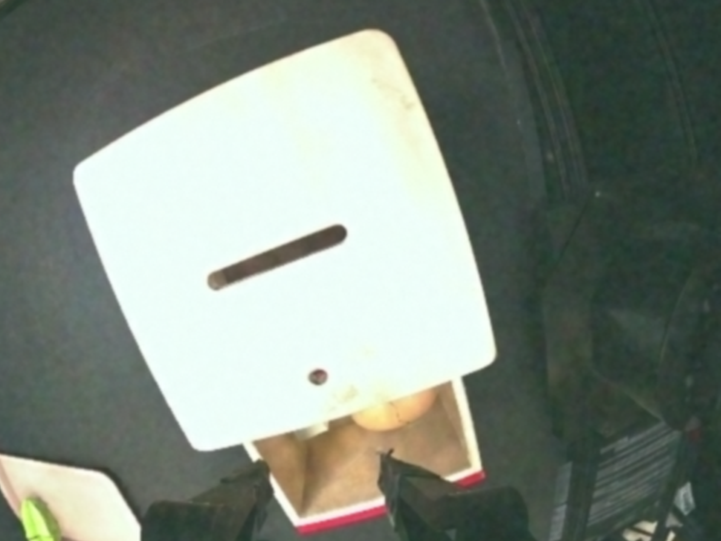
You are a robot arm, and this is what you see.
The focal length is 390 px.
For the fingers to line up with point (176,343), the hand should shift 6.5 cm left.
Seen from the gripper's frame, the fingertips reach the beige tray at (106,512) by moving 22.8 cm left, 16.5 cm down and 18.0 cm forward.
The lateral correction needed for point (122,320) is to the left.
From where the picture was taken, point (176,343) is about 16.1 cm away.
